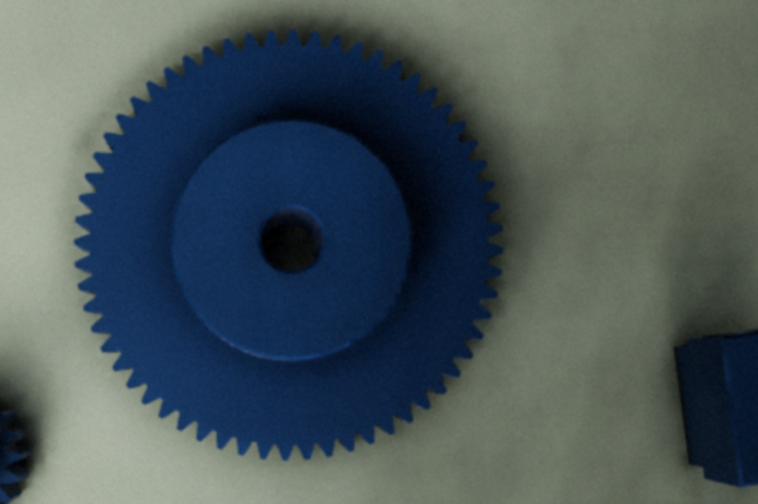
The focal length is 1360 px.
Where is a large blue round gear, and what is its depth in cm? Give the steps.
Position in the image: (415, 292)
Edge pixels: (289, 30), (289, 456)
Apparent size = 456 − 30 = 426 px
Real size ≈ 6.1 cm
Distance = focal length × real size / apparent size = 1360 × 6.1 / 426 = 19.5 cm
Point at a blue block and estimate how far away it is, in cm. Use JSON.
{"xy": [737, 391], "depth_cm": 18.4}
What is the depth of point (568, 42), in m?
0.207
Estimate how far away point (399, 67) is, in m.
0.196
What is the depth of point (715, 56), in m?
0.207
